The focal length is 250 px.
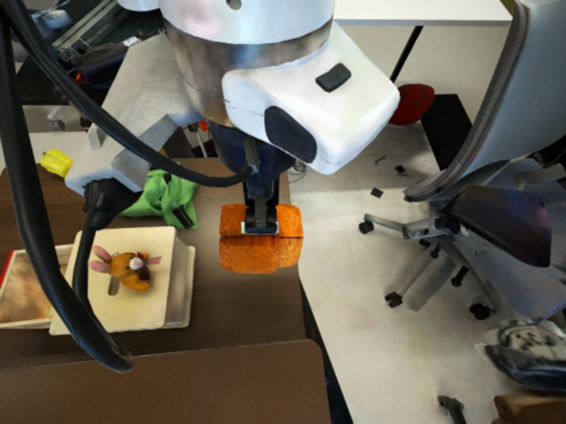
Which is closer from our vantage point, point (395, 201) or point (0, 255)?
point (0, 255)

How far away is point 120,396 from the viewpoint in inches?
11.44

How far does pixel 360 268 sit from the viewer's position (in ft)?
3.951

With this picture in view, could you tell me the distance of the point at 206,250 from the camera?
497mm

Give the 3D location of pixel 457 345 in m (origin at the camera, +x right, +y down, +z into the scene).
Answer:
(0.769, 0.590, 1.085)

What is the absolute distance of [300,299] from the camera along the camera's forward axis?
46.9cm

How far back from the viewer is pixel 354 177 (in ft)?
4.647

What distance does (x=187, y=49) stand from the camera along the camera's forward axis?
0.374ft

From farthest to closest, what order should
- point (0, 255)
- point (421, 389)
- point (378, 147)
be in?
point (378, 147)
point (421, 389)
point (0, 255)

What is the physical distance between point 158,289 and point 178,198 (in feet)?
0.727

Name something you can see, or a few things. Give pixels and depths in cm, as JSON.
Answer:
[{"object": "plush toy", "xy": [113, 266], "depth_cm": 31.6}, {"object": "yellow bell pepper", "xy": [49, 160], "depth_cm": 51.3}]

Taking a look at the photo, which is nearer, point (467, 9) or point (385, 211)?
point (467, 9)

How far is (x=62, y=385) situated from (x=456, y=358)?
134.3 centimetres

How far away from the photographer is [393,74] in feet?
5.021

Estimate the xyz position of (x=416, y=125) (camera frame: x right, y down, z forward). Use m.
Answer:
(0.867, -0.562, 1.606)

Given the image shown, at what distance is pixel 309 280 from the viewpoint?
1.168 metres

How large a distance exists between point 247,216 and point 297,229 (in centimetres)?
12.6

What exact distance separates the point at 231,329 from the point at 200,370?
0.136 meters
